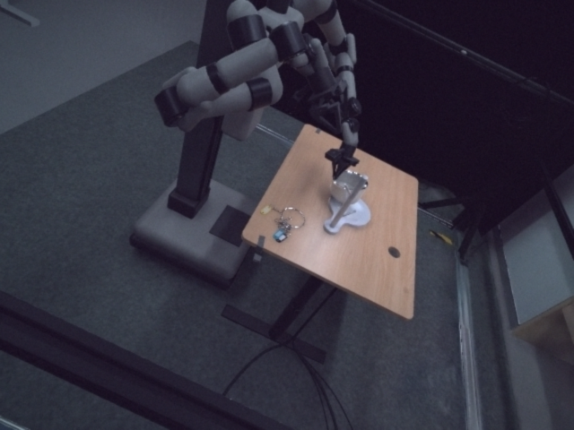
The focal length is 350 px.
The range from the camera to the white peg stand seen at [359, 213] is 4.3 ft.
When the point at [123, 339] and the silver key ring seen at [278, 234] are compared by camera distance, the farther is the point at [123, 339].
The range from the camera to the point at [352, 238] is 4.1 ft.
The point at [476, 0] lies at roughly 6.7 ft from the camera.
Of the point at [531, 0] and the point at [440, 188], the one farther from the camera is the point at [440, 188].
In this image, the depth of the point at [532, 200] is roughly 8.0 ft.
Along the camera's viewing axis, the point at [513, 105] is 7.6 ft out.
